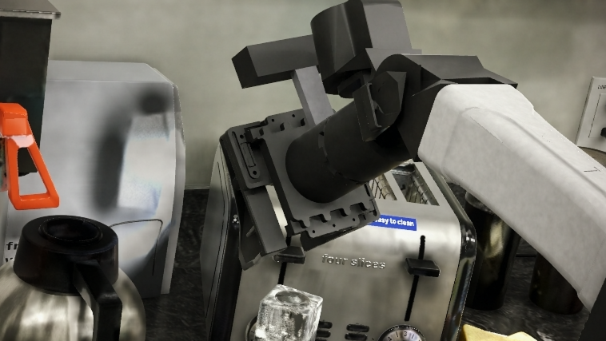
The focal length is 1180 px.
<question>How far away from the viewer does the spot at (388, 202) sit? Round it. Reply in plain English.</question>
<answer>The scene depth at the spot at (388, 202) is 1.3 m.</answer>
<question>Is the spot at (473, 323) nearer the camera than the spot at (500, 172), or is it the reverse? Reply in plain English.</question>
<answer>Between the spot at (473, 323) and the spot at (500, 172), the lens is nearest to the spot at (500, 172).</answer>
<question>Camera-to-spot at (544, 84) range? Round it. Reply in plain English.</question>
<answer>The camera is separated from the spot at (544, 84) by 1.7 m.</answer>
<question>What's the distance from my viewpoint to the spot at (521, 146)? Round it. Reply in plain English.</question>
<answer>In camera coordinates, the spot at (521, 146) has a depth of 0.7 m.</answer>
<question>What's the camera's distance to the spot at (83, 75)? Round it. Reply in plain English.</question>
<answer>From the viewpoint of this photo, the spot at (83, 75) is 1.2 m away.</answer>
